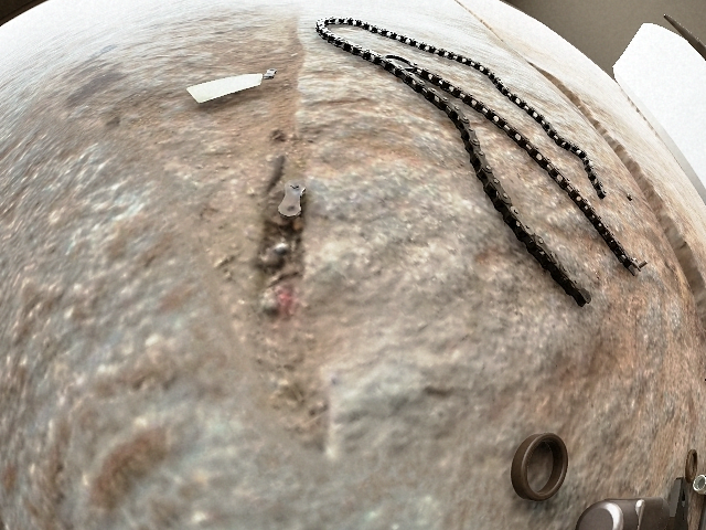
Measured from the camera, the dark metal bicycle chain at x=480, y=160 is 17.5cm away.
The real-world distance between the loose chain link at x=288, y=208 and the dark metal bicycle chain at x=480, y=160 is approximately 12.3cm.
For the metal ring at x=516, y=472 versus the flat off-white strip at x=227, y=84, the deeper object is the flat off-white strip.
From the lens, the loose chain link at x=288, y=208 is about 13.4cm away.
The distance from the camera to the spot at pixel x=507, y=205 is 16.2cm.
Compared with the spot at pixel x=119, y=438, the spot at pixel x=686, y=225 is farther from the lens by 16.4cm.
